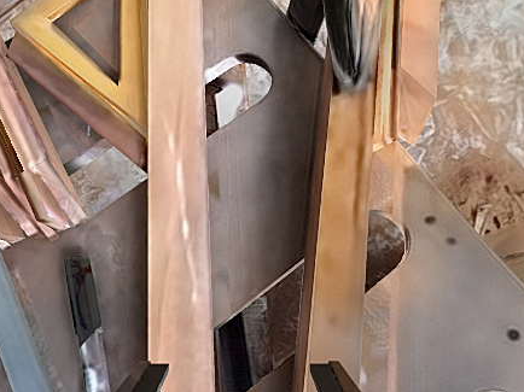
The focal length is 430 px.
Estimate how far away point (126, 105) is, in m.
0.287
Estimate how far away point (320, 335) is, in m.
0.219
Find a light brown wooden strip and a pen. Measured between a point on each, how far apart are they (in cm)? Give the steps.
Light brown wooden strip: pixel (173, 197), depth ~ 25.3 cm
Pen: pixel (93, 340), depth ~ 25.3 cm
Gap across the image ~ 9.8 cm
Depth gap = 25.3 - 25.3 = 0.0 cm
Distance = sqrt(gap across the image**2 + depth gap**2) = sqrt(9.8**2 + 0.0**2) = 9.8 cm
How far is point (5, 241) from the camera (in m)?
0.271
